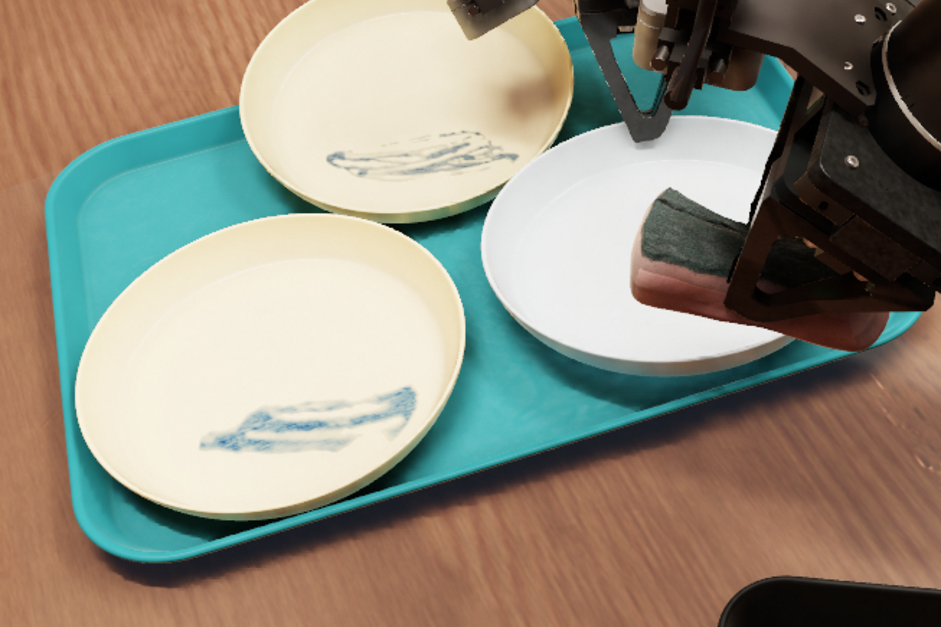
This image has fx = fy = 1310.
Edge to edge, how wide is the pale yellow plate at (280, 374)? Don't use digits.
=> one hundred eighty-five millimetres
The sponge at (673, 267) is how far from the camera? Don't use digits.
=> four hundred seventy-nine millimetres
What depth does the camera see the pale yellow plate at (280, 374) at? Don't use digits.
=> six hundred twenty-six millimetres
